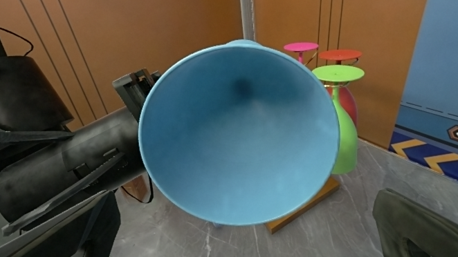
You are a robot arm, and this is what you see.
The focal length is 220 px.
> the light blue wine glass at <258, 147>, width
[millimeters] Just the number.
84
